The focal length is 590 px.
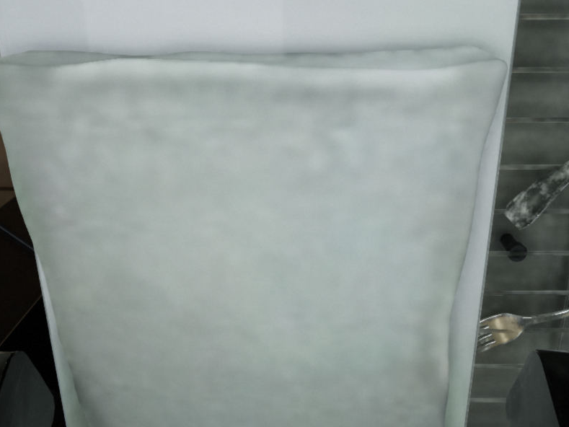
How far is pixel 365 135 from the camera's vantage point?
0.087 metres

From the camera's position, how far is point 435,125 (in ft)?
0.283

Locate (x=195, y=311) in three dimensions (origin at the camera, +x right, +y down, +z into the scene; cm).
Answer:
(-1.4, 1.6, 9.7)

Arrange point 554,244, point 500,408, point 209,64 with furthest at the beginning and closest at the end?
point 500,408, point 554,244, point 209,64

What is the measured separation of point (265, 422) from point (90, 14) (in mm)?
77

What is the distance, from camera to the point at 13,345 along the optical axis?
95.8 centimetres

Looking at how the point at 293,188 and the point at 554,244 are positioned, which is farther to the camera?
the point at 554,244

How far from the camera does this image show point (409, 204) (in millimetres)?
90

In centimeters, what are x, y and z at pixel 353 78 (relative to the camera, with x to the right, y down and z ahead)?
(1.0, -1.9, 8.3)

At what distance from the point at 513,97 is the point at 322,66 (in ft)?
0.952

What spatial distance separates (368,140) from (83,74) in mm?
42

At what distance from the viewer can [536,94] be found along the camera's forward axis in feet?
1.114

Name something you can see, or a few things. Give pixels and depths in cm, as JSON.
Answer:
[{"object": "sink bottom grid", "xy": [517, 248], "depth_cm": 34.9}]

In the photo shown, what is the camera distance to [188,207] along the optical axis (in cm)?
9.1

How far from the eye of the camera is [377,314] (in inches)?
3.77

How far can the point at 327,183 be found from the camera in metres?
0.089

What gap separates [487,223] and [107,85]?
0.239ft

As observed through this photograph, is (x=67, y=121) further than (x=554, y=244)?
No
